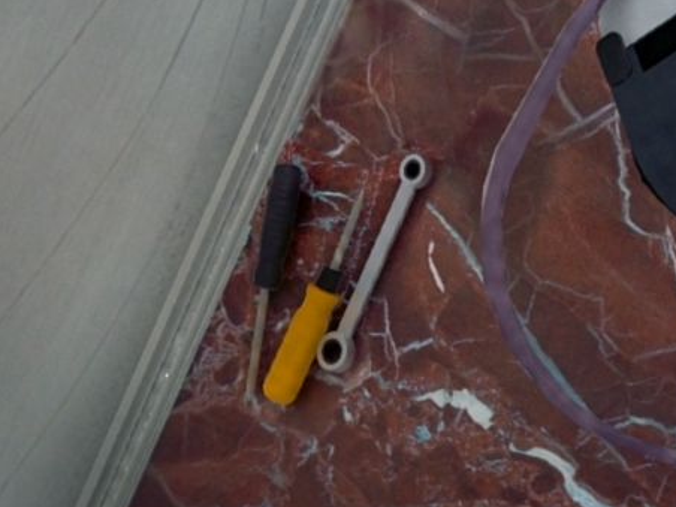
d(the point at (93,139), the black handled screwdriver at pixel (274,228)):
0.13 meters
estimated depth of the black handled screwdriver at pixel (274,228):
1.68 meters
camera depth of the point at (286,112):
1.73 meters
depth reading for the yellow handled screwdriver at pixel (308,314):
1.65 meters
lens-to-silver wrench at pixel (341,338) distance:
1.65 meters
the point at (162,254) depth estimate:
1.79 meters
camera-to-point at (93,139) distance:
1.70 meters
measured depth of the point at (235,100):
1.78 meters
